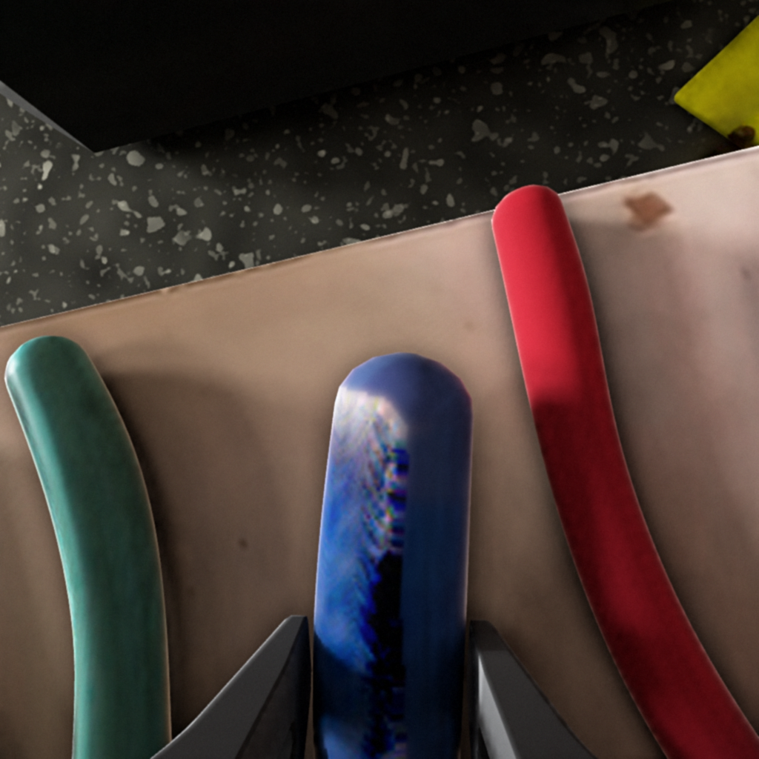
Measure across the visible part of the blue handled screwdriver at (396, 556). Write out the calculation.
Physical size ≈ 2.2 cm
Endpoints: (318, 554), (468, 559)
Apparent size = √((468 − 318)² + (559 − 554)²) = 150 px
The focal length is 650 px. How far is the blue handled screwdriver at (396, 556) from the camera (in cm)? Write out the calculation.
Distance from the camera = focal length × physical size / apparent size = 650 × 2.2 / 150 = 9.5 cm
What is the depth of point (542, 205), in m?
0.10
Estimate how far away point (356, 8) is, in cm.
40.4
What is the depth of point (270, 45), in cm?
42.2
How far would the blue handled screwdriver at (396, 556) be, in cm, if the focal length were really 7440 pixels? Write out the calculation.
Distance from the camera = focal length × physical size / apparent size = 7440 × 2.2 / 150 = 109.1 cm
